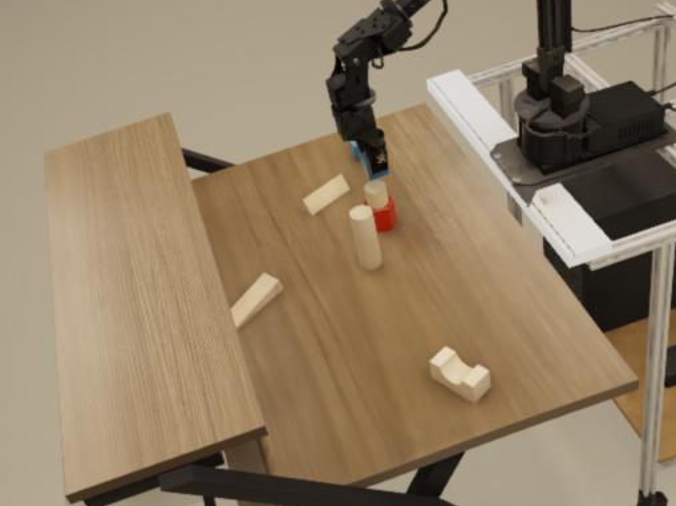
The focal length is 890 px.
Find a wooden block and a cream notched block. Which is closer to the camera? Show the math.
Wooden block: pixel (243, 308), depth ≈ 116.6 cm
Cream notched block: pixel (476, 379), depth ≈ 97.3 cm
Compare the depths: 97.3 < 116.6
Closer: cream notched block
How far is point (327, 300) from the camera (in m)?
1.157
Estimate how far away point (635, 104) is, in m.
1.263
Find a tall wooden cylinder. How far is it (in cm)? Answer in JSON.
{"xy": [367, 234], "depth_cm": 114.3}
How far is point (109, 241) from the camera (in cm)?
113.6
